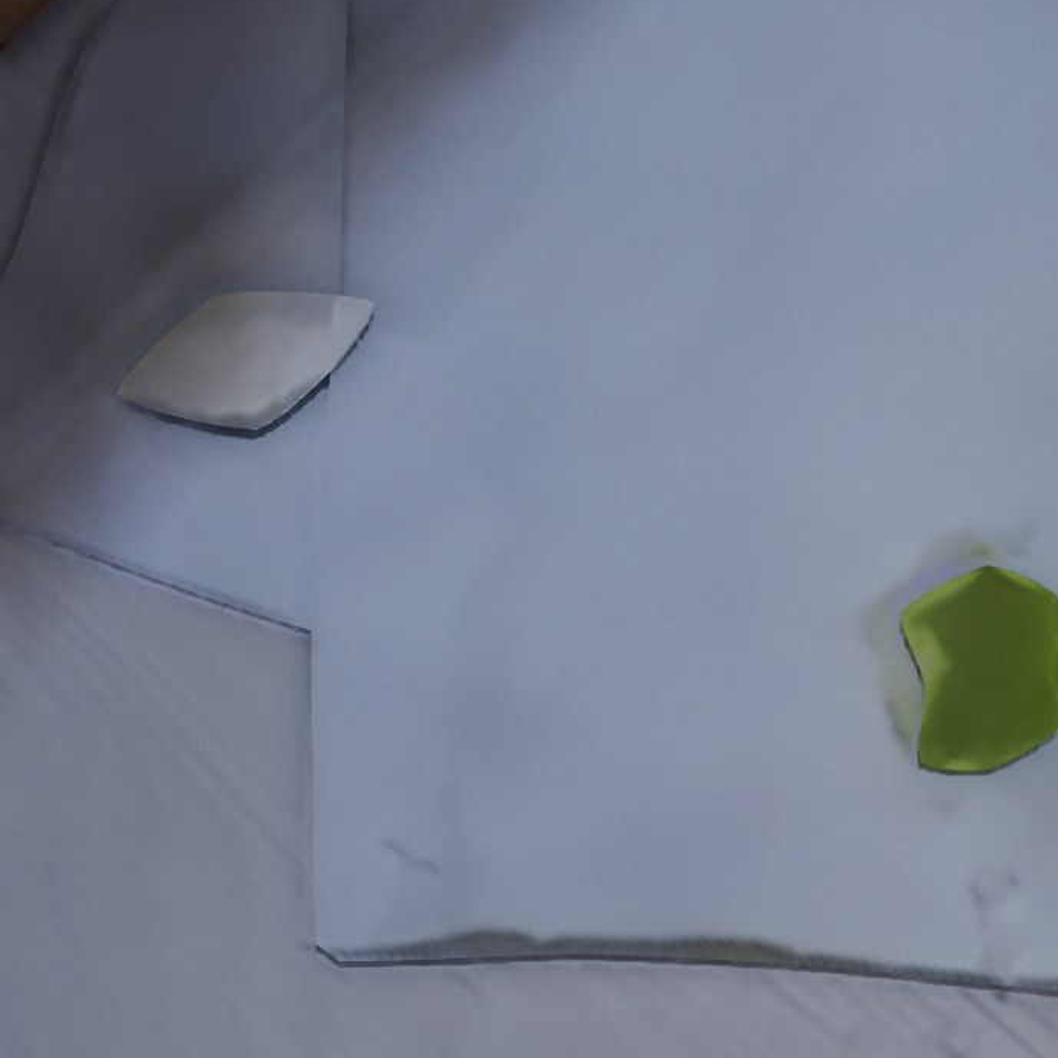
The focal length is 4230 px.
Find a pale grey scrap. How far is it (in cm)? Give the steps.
Location: (255, 347)
Endpoints: (204, 302), (295, 403)
Span in the image = √((295 − 204)² + (403 − 302)²) = 136 px
Real span ≈ 2.0 cm
Depth = focal length × real span ÷ span in the image = 4230 × 2.0 ÷ 136 = 62.2 cm
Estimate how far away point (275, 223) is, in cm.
59.3
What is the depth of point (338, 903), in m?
0.555
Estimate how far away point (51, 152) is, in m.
0.592
